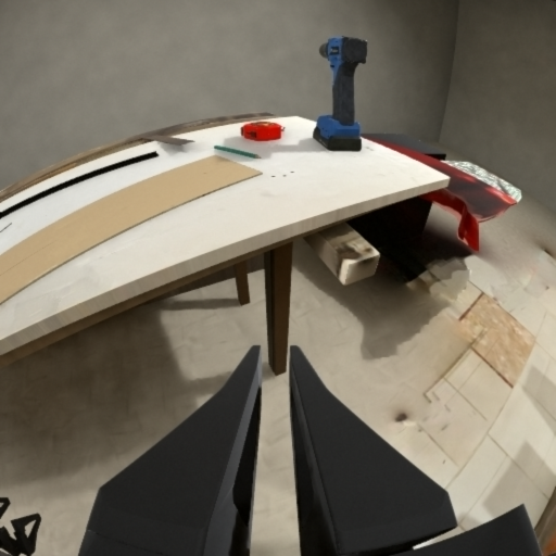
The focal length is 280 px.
1. So is the large white panel at 235,216 left of the fingers, or right of them?
left
2. By how much, and which way, is the thin rectangular board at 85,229 off to the side of the gripper, in centimetres?
left 25.4
3. Relative to the gripper, how far over to the left or right is pixel 258,205, in centimetres?
left 2.3
4. Which direction, left or right, aligns the end effector with pixel 266,219?
left
5. For alignment with pixel 244,224, would you move the gripper left or right?
left
6. Would the thin rectangular board remain out ahead of the end effector after it moves 34 cm forward? Return a boolean.
False
